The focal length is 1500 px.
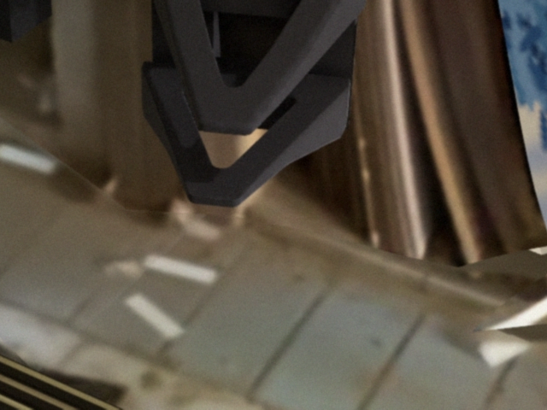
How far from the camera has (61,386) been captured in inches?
37.11

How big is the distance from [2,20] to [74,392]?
0.475m

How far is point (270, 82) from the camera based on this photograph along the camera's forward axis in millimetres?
421

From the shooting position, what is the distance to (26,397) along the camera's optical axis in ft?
3.065

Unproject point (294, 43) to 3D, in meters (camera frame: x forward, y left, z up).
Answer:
(0.431, -0.006, 0.047)

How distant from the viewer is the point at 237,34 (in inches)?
19.89

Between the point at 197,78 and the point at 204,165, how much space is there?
3.0 cm

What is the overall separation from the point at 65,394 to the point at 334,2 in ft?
1.804

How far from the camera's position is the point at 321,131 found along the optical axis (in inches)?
18.57

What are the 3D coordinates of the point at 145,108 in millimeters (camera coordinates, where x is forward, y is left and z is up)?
(488, 42, 32)

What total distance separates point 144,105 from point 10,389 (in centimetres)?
48.9

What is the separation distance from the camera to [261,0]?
17.84 inches

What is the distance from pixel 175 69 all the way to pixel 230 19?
0.030m

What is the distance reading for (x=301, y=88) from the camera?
0.478m

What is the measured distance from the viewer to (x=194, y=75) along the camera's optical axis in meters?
0.423

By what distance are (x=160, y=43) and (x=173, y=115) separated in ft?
0.114

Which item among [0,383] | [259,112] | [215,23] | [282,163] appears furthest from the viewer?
[0,383]

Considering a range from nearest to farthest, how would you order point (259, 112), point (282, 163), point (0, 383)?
point (259, 112)
point (282, 163)
point (0, 383)

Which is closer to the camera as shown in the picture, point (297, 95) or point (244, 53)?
point (297, 95)

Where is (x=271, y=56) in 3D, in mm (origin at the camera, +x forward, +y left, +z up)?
(428, 1, 42)

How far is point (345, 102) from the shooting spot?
48.3cm

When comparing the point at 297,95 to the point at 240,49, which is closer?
the point at 297,95

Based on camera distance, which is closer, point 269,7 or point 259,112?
point 259,112
